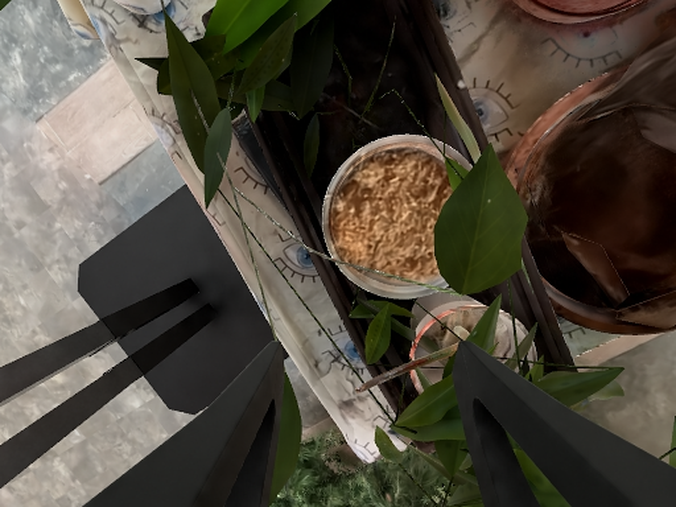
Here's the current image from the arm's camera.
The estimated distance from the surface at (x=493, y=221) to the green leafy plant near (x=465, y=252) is 14 mm.
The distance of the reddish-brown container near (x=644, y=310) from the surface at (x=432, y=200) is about 240 mm.
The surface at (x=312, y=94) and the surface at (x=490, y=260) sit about 152 mm from each other.
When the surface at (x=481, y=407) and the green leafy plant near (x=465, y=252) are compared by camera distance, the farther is the green leafy plant near (x=465, y=252).
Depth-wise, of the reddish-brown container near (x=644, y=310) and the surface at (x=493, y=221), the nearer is the surface at (x=493, y=221).
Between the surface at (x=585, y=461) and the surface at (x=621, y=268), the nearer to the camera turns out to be the surface at (x=585, y=461).
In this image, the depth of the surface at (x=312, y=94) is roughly 205 mm.
